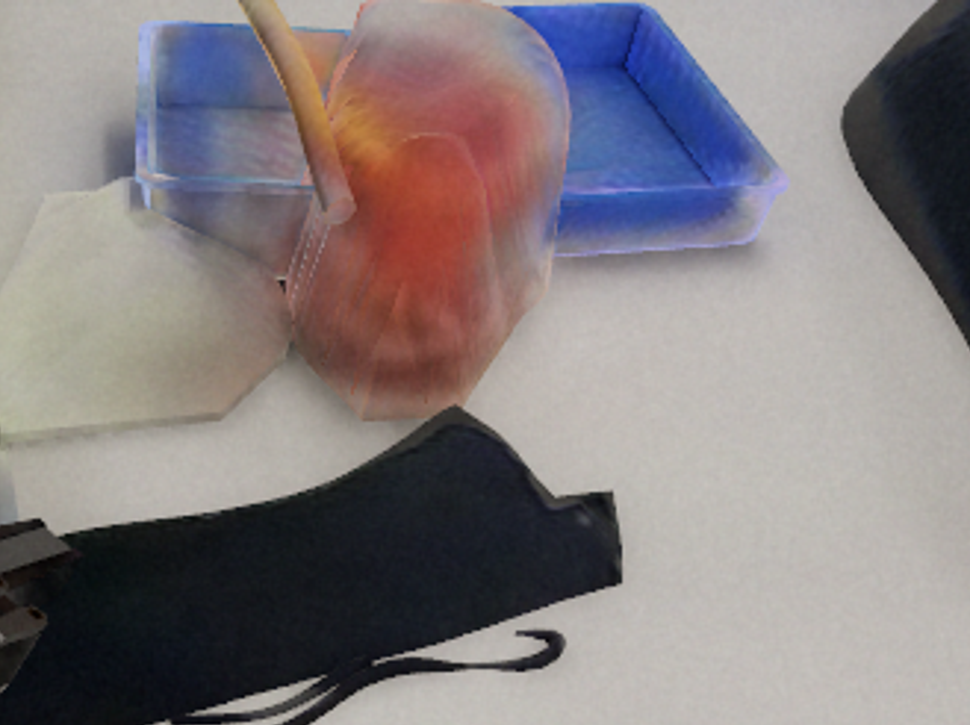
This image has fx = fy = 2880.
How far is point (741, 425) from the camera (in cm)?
127.2
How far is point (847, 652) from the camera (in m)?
1.139
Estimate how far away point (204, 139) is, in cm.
144.9
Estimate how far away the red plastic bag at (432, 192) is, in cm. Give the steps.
Physical span ≈ 12.1 cm
Edges: (306, 213), (565, 171)
Span in pixels = √((565 - 306)² + (213 - 171)²) = 262 px
Depth = focal length · physical span / span in pixels = 2880 · 12.1 / 262 = 133.0 cm
